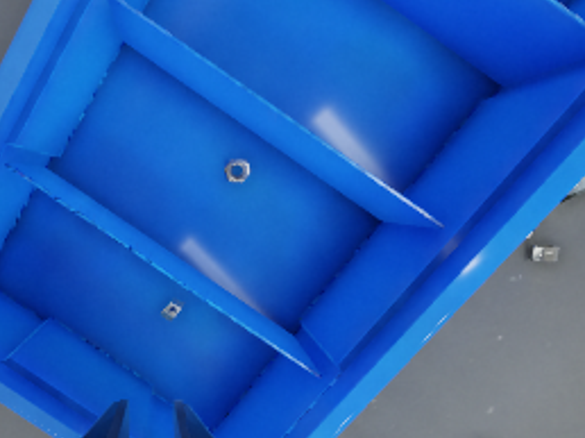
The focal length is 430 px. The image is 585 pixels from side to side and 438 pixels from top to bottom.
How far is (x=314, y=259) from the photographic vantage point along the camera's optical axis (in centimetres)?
26.8

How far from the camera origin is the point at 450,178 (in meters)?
0.249

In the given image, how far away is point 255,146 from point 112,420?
7.15 inches

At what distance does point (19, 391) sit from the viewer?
0.155 metres

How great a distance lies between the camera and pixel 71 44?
16.9 centimetres

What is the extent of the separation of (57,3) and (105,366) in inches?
7.23

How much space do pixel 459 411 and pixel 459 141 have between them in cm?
16.0

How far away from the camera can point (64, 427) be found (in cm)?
16.0

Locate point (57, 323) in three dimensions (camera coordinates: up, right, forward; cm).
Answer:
(-6.4, -14.6, 22.8)

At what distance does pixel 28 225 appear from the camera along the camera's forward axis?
0.729 feet

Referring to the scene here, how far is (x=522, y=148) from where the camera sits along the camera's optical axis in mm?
218

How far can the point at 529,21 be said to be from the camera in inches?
9.28

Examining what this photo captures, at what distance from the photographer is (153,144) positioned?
0.787 ft

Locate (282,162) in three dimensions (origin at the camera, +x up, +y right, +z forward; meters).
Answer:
(0.028, -0.015, 0.259)

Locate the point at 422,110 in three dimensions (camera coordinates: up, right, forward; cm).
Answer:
(5.1, 5.3, 27.6)
